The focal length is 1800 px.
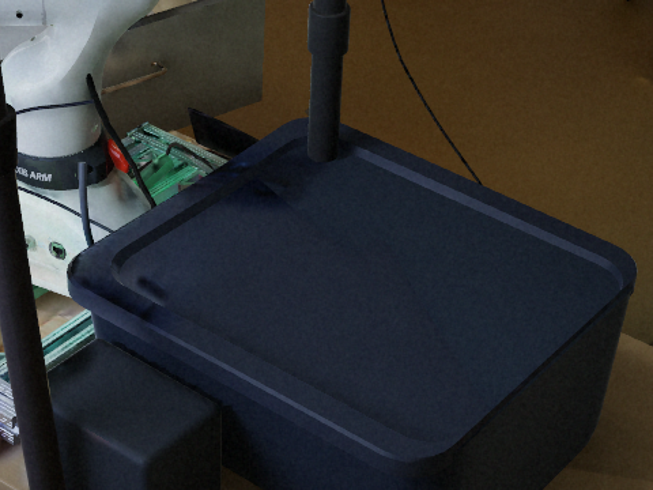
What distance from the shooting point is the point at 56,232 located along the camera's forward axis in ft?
6.46

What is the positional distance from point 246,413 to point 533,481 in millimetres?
299

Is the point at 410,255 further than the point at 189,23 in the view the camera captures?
No

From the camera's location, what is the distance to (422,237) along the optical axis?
6.099ft

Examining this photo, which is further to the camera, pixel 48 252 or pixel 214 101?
pixel 214 101

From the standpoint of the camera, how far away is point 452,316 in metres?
1.75

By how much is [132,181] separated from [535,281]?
1.609ft

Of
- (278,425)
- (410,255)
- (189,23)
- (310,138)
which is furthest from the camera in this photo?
(189,23)

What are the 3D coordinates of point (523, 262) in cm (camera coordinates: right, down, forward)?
(20.0, 1.7, 183.0)

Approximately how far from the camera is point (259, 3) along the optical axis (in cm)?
251.4

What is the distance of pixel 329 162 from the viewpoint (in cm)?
196.6

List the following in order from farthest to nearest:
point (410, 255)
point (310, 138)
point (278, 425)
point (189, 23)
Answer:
point (189, 23), point (310, 138), point (410, 255), point (278, 425)

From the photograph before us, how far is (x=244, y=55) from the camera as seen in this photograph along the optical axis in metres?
2.55

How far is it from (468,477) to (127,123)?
100.0 cm

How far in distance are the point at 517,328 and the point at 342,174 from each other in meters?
0.31

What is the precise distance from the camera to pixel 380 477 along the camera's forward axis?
5.357 feet

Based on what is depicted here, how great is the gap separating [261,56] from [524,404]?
3.347 feet

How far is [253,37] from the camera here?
2.54 m

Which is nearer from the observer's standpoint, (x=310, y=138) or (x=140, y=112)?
(x=310, y=138)

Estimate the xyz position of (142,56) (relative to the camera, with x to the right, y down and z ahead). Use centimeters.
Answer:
(-24.8, -25.4, 243.0)

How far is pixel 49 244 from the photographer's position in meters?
1.99

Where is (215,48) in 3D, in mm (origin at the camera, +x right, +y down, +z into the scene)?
(-154, -273, 2506)

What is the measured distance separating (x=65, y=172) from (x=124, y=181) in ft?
0.25
